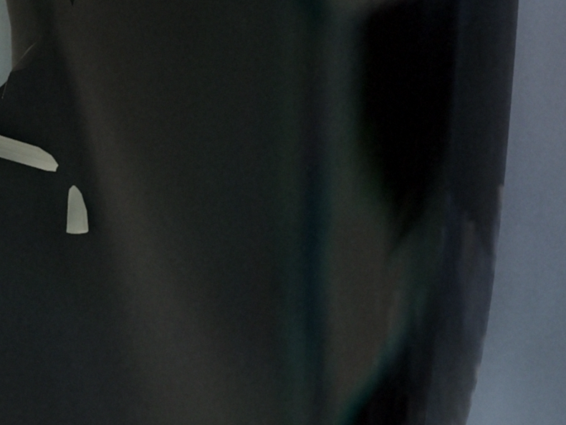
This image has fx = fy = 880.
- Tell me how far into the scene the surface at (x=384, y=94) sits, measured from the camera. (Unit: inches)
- 5.1 in.
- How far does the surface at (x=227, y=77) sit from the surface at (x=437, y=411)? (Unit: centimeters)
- 7.0 cm.
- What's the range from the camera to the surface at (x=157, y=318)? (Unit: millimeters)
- 185 mm.
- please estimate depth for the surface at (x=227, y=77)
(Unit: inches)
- 5.5 in.
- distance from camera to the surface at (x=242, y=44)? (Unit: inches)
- 5.4 in.
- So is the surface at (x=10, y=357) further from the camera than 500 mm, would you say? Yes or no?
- No.
